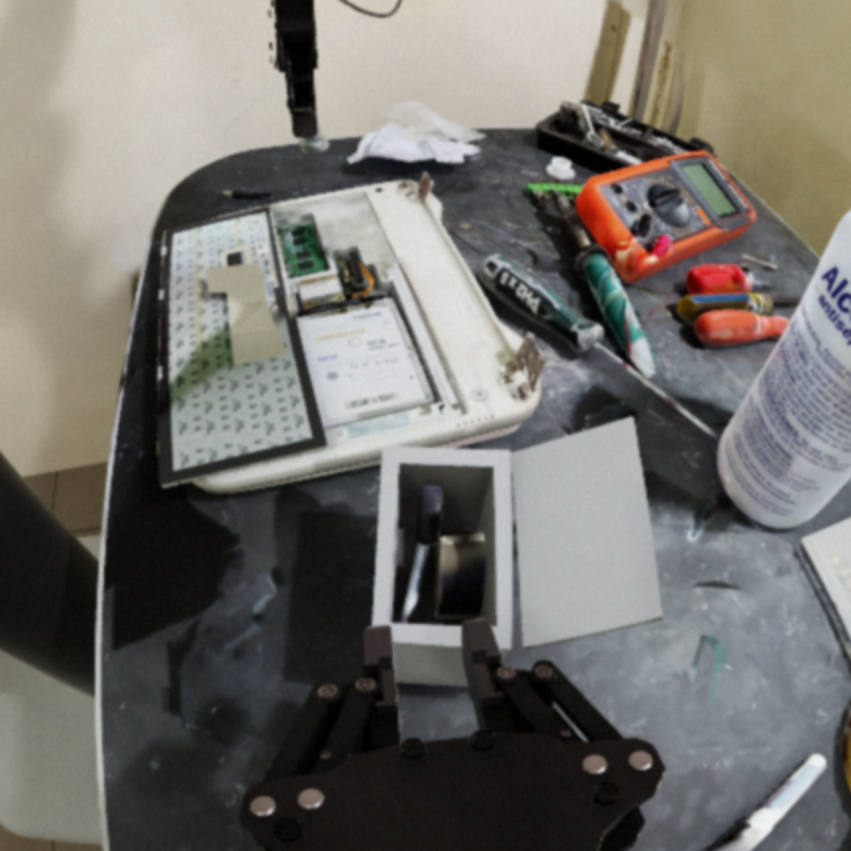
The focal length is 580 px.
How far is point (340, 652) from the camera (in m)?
0.265
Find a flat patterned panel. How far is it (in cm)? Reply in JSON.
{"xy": [219, 370], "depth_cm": 34.5}
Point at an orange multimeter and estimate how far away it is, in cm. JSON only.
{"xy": [668, 207], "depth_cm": 43.6}
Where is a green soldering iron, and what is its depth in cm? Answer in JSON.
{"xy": [601, 284], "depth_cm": 40.9}
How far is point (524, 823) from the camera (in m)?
0.090
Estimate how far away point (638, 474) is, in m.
0.212
